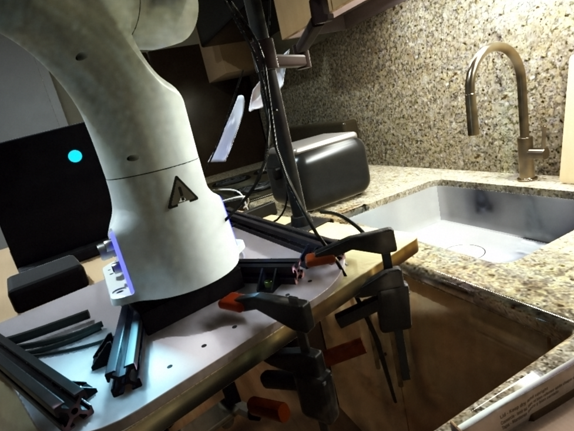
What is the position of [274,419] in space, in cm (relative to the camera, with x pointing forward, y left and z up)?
(47.7, 1.5, -24.8)

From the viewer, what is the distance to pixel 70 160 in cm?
84.8

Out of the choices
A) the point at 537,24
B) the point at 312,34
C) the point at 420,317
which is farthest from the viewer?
the point at 537,24

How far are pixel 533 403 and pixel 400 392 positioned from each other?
691 millimetres

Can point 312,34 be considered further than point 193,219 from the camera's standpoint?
Yes

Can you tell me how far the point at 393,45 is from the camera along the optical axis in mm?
1436

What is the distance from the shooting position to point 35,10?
13.00 inches

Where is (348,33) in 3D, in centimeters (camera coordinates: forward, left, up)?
(164.4, -25.7, 76.7)

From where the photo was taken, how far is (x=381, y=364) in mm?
1056

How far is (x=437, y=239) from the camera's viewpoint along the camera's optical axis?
1.201 meters

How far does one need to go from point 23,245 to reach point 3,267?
22.7 centimetres

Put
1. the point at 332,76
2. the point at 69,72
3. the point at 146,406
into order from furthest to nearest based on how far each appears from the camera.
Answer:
the point at 332,76
the point at 69,72
the point at 146,406

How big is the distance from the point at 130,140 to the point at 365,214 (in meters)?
0.893

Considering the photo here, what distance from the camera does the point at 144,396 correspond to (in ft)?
1.193

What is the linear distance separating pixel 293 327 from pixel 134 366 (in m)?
0.159

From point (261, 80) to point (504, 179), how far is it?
0.891 metres

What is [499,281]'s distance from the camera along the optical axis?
62.6 cm

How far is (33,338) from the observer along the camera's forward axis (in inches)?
20.52

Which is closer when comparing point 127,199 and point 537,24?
point 127,199

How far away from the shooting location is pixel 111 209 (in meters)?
0.944

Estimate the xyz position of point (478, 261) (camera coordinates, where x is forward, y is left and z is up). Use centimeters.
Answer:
(70.5, -34.6, -8.3)

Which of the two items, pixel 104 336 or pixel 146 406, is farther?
pixel 104 336

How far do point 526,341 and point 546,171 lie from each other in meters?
0.671
